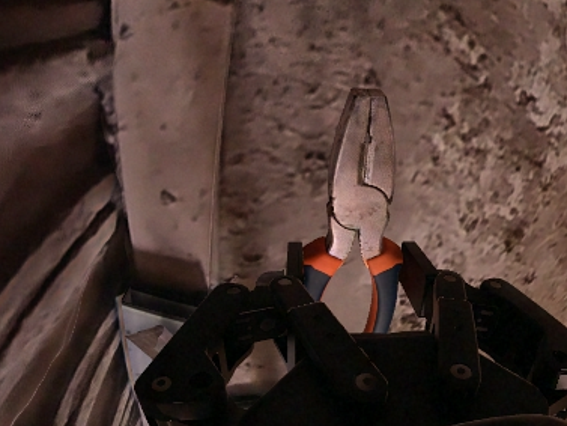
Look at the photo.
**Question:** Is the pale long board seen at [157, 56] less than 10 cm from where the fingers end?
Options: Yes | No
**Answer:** No

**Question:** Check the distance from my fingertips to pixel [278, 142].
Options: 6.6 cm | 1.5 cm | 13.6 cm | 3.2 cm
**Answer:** 13.6 cm

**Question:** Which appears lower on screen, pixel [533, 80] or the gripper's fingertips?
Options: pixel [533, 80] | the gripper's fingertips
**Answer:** the gripper's fingertips

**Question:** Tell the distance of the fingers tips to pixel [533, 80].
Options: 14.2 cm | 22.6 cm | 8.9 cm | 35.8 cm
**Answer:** 22.6 cm

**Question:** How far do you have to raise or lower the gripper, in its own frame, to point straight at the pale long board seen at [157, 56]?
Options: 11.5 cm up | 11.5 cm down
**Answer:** 11.5 cm up

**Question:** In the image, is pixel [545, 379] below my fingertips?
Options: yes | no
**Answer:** yes

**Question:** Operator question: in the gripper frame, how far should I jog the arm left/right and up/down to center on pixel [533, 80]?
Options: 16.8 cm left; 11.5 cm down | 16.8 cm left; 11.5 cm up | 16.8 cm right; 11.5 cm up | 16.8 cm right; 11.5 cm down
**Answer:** 16.8 cm right; 11.5 cm up

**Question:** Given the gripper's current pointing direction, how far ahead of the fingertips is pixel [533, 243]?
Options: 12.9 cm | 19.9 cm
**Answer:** 12.9 cm

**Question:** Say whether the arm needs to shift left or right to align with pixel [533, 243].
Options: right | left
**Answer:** right

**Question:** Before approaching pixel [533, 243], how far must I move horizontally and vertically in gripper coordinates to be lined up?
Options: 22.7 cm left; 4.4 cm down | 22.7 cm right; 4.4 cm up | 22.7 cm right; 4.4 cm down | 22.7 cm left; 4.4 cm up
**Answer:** 22.7 cm right; 4.4 cm down

